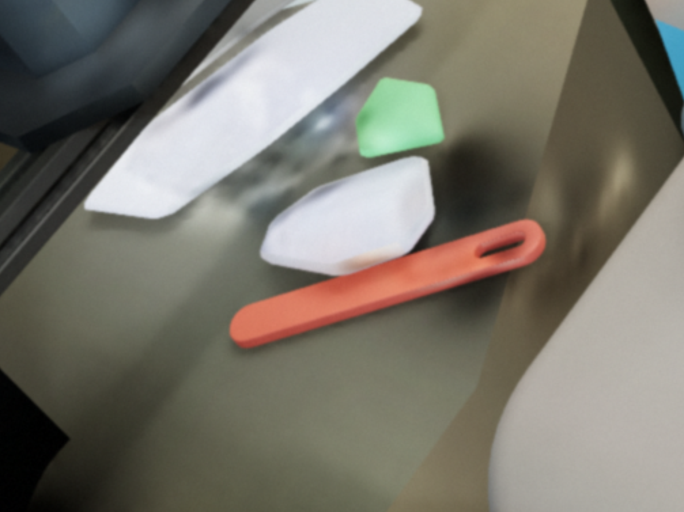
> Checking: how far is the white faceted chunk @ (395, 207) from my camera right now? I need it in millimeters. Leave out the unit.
807
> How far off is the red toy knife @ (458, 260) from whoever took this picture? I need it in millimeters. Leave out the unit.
791
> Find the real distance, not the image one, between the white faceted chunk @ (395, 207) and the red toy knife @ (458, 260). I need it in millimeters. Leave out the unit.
43
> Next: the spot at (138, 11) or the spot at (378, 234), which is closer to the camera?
spot at (138, 11)
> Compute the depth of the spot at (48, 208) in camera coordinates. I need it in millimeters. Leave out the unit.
542
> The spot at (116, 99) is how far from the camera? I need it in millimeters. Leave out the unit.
527
